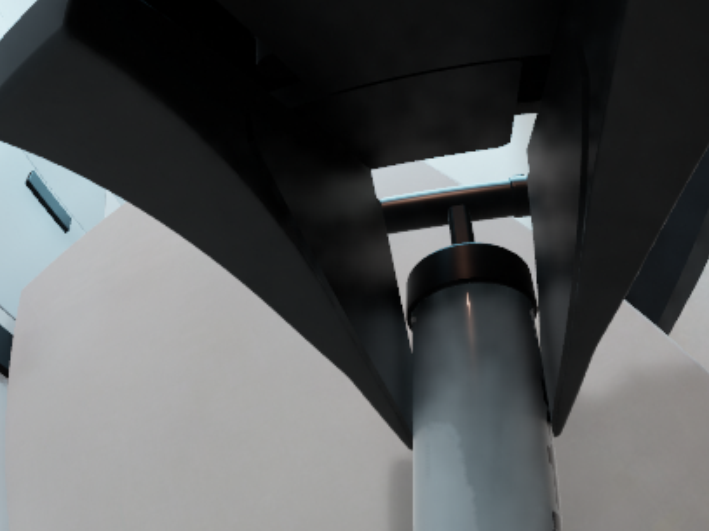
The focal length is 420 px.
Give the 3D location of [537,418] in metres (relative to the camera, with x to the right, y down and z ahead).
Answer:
(0.039, 0.033, 0.080)

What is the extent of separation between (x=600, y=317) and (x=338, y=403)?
0.447 ft

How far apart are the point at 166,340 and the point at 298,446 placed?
0.121 metres

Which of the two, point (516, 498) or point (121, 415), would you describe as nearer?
point (516, 498)

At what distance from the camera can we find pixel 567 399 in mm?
80

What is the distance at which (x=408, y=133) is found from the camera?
0.095m

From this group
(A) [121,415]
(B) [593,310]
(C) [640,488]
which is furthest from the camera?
(A) [121,415]

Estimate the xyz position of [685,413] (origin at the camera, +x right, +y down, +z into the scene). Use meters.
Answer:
(0.135, 0.057, 0.125)

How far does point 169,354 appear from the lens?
23.0 cm

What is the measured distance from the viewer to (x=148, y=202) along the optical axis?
0.174 ft

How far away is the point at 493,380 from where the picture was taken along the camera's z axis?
0.084 m

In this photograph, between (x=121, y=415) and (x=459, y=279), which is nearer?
(x=459, y=279)

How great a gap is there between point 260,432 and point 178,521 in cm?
6.1

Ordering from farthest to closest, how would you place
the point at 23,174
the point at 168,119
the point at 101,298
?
the point at 23,174 > the point at 101,298 > the point at 168,119

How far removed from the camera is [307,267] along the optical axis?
0.064 m

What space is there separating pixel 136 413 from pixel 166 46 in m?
0.225

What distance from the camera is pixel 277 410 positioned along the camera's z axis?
0.185 metres

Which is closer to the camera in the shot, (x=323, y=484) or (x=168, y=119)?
(x=168, y=119)

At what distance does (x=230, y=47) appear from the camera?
74mm

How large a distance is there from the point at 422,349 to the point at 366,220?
0.034 m

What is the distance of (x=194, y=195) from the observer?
52 millimetres

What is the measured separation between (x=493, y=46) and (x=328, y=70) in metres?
0.026

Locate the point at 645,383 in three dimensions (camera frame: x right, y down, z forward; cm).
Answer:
(12.2, 4.7, 14.0)
